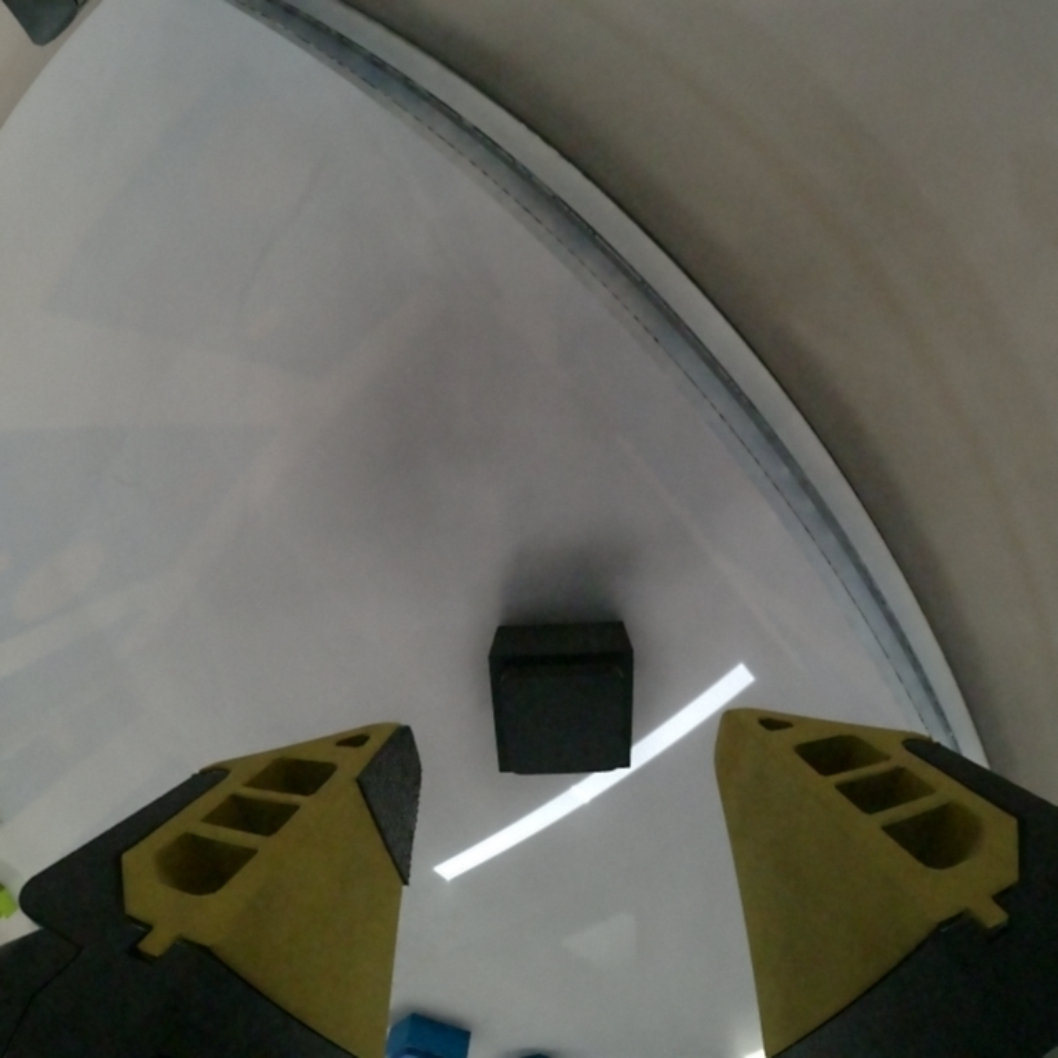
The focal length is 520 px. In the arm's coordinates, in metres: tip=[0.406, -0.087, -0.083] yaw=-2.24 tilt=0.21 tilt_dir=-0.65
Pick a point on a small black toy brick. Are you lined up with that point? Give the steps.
Small black toy brick: at (568, 679)
Spot straight below the gripper: (564, 698)
Error right in the image: about 0.000 m
Error up in the image: about 0.004 m
Image right, in the arm's axes = (cos(yaw), sin(yaw)) = (cos(-2.24), sin(-2.24)) = (-0.620, -0.784)
Image up, in the arm's axes = (-sin(yaw), cos(yaw)) = (0.784, -0.620)
Move = error right * image right + error up * image up = 0.000 * (-0.620, -0.784) + 0.004 * (0.784, -0.620) = (0.003, -0.002) m
New position = tip + move = (0.406, -0.087) + (0.003, -0.002) = (0.409, -0.089) m
Distance to move = sqrt(0.003^2 + (-0.002)^2) = 0.004 m
Lined up (within 0.02 m)? 0.004 < 0.02, so yes
